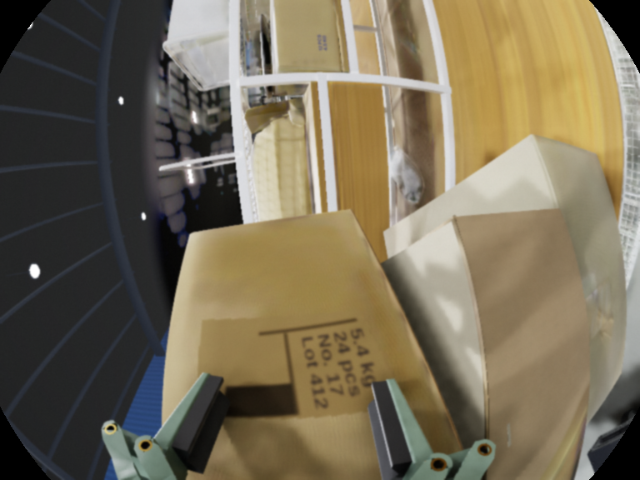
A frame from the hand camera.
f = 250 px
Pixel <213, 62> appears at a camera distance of 0.66 meters.
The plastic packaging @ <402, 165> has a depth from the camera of 0.98 meters.
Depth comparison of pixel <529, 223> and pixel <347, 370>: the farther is pixel <529, 223>.
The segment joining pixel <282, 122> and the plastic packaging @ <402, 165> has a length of 0.54 meters.
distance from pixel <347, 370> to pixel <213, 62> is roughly 0.97 meters
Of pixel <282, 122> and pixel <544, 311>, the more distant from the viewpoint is pixel <282, 122>.
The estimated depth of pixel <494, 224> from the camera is 0.15 meters.
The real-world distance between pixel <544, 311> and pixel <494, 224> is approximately 0.09 meters.
